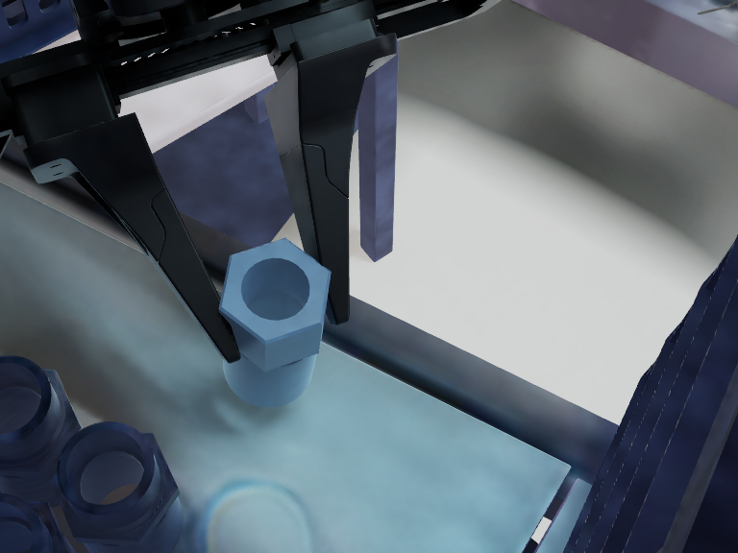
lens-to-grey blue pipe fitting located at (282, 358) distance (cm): 32.7
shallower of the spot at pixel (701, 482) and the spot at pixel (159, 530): spot at pixel (701, 482)
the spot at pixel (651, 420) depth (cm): 31.2
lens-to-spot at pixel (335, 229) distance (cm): 32.3
